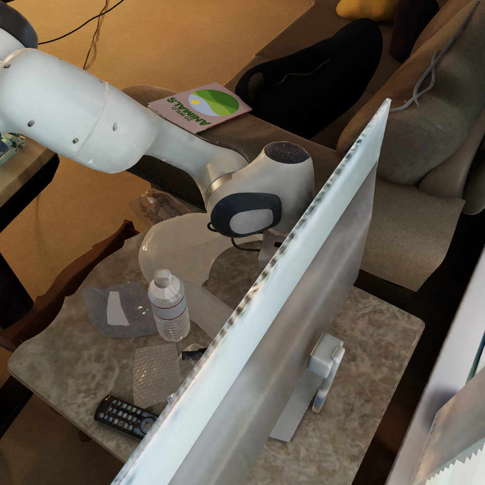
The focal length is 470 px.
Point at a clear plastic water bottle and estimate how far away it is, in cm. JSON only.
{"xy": [175, 318], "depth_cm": 85.2}
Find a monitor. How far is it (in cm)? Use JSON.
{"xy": [315, 271], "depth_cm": 63.2}
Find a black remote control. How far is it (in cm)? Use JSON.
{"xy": [136, 419], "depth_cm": 81.2}
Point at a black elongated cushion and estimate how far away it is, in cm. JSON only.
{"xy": [337, 71], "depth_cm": 123.8}
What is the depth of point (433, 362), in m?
1.491
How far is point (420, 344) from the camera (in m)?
1.528
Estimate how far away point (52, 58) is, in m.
0.548
